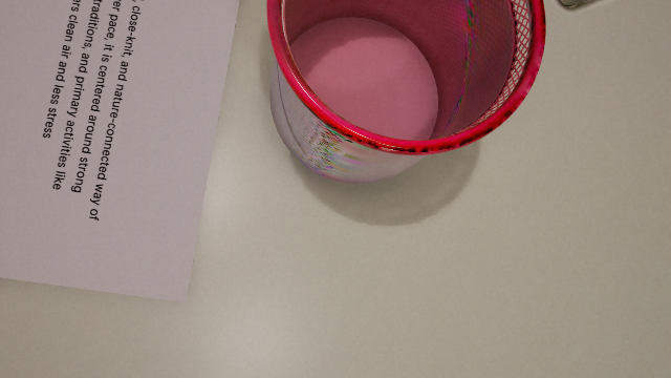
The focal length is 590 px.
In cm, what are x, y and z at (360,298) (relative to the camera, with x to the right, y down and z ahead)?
(1.1, 4.9, 26.5)

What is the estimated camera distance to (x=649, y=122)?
299 mm

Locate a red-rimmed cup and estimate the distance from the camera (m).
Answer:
(415, 81), 0.280 m

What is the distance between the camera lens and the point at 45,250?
0.810ft

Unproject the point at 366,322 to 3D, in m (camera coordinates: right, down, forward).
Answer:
(0.014, 0.059, 0.264)

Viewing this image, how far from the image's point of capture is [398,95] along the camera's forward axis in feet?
0.912

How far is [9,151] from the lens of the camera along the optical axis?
25.0 cm

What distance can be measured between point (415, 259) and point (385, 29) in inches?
4.28

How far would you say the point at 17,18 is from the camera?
258mm

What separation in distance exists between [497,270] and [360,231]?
0.221 feet

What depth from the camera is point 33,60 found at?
10.10 inches

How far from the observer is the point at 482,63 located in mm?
228

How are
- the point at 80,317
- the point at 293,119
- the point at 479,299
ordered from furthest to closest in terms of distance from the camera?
the point at 479,299
the point at 80,317
the point at 293,119

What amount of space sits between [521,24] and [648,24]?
0.151 m

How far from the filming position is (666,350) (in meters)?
0.284

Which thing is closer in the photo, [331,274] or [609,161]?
[331,274]

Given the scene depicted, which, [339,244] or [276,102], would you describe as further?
[339,244]

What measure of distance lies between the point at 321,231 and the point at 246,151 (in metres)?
0.049
